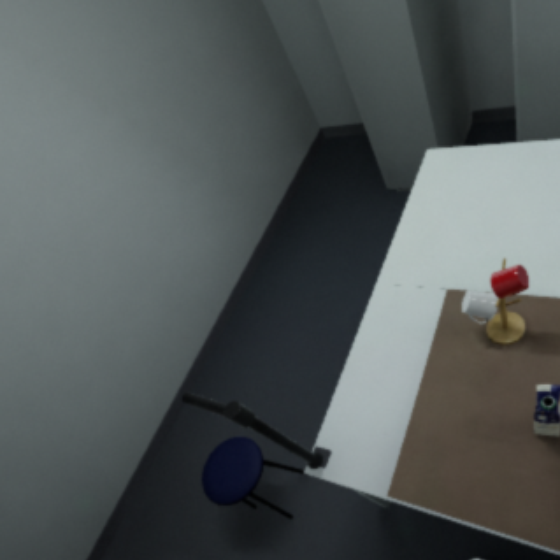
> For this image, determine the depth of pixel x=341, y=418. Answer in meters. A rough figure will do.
1.4 m or so.
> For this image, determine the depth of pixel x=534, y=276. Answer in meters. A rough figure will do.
1.3 m or so.
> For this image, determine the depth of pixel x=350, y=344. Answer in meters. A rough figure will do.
2.5 m or so.
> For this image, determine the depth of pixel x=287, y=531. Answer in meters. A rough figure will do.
1.9 m or so.
